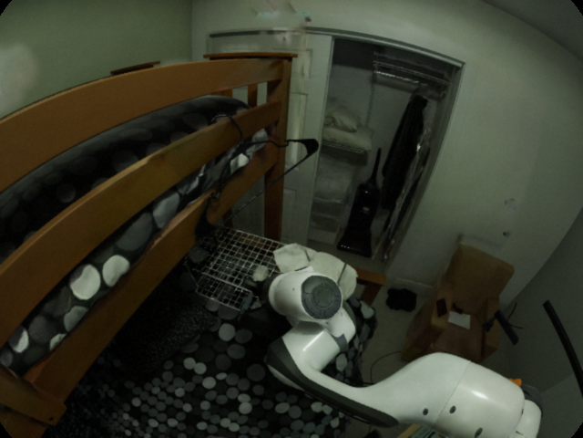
Not the pixel distance, the real one: how far is the vacuum cleaner located at (x=364, y=194) from the pale flat rectangle located at (x=452, y=318), in mm? Format: JSON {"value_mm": 1419}
From where the camera stands, is the black hanger located at (x=203, y=224) or the pale flat rectangle located at (x=452, y=318) closer? Format: JSON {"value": "black hanger"}
Quick one: the vacuum cleaner located at (x=364, y=194) nearer the lens than the spot at pixel (x=222, y=195)? Format: JSON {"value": false}
Which of the spot at pixel (x=127, y=313) and the spot at pixel (x=214, y=325) is the camera farther from? Format: JSON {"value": "spot at pixel (x=214, y=325)"}
Tell me whether the spot at pixel (x=275, y=357) is closer to the camera than the spot at pixel (x=355, y=200). Format: JSON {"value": true}
